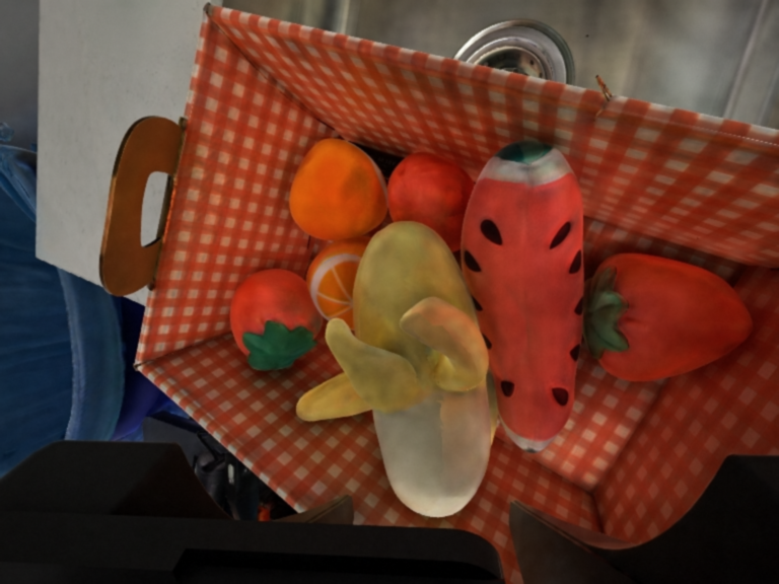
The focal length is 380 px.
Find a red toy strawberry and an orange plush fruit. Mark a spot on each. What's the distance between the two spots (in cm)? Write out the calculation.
Red toy strawberry: pixel (289, 323), depth ≈ 19.6 cm
Orange plush fruit: pixel (317, 205), depth ≈ 18.8 cm
Offset across the image ≈ 6.2 cm
Depth offset = 19.6 - 18.8 = 0.8 cm
Straight-line distance = sqrt(offset across the image^2 + depth offset^2) = sqrt(6.2^2 + 0.8^2) = 6.3 cm
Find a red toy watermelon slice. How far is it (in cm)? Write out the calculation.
Location: (523, 312)
Edge pixels: (471, 297), (583, 295)
Apparent span = sqrt((583 - 471)^2 + (297 - 295)^2) = 112 px
Real span ≈ 4.6 cm
Distance = focal length * real span / apparent span = 380 * 4.6 / 112 = 15.6 cm
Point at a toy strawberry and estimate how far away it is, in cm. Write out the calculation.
Location: (633, 342)
Edge pixels: (667, 258), (667, 376)
Apparent span = 376 - 258 = 118 px
Real span ≈ 4.8 cm
Distance = focal length * real span / apparent span = 380 * 4.8 / 118 = 15.5 cm
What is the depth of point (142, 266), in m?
0.175
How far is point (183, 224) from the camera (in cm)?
18.5
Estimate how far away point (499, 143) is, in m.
0.144
